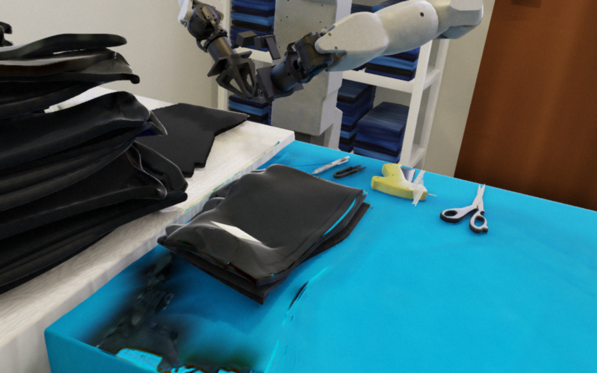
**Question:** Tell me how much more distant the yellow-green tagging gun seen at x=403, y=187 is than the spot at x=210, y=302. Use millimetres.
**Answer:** roughly 350 mm

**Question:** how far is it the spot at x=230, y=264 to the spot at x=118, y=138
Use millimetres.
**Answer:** roughly 257 mm

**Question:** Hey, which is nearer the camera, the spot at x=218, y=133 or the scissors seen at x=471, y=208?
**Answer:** the scissors seen at x=471, y=208

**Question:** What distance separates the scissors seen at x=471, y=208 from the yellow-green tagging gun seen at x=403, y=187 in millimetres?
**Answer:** roughly 143 mm

